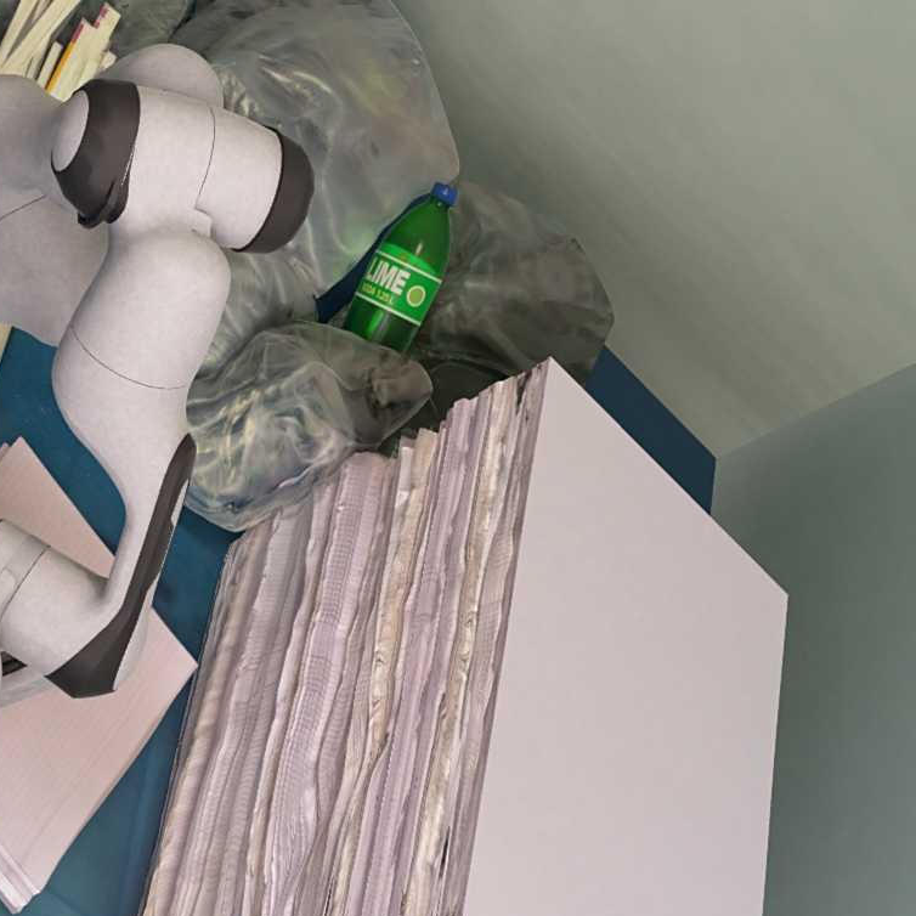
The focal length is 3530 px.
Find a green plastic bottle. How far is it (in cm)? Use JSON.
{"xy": [416, 236], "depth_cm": 386.6}
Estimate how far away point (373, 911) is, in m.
3.161
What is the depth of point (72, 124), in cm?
279.3
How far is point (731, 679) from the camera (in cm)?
359.6
